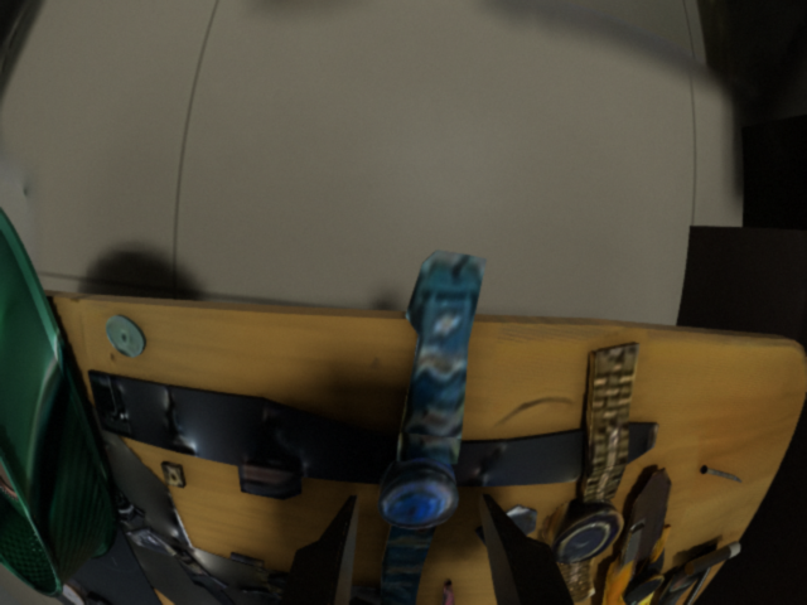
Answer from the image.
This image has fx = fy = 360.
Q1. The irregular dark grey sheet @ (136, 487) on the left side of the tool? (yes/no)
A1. Yes.

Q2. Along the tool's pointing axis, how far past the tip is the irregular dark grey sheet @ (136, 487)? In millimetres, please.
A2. Approx. 12 mm.

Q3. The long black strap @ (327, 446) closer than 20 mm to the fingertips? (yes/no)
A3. No.

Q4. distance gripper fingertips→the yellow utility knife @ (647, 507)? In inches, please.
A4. Approx. 4.5 in.

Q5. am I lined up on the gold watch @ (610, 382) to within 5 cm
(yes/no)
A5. No.

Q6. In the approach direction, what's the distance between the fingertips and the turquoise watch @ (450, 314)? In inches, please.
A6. Approx. 0.4 in.

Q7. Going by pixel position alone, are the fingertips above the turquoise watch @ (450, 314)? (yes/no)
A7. No.

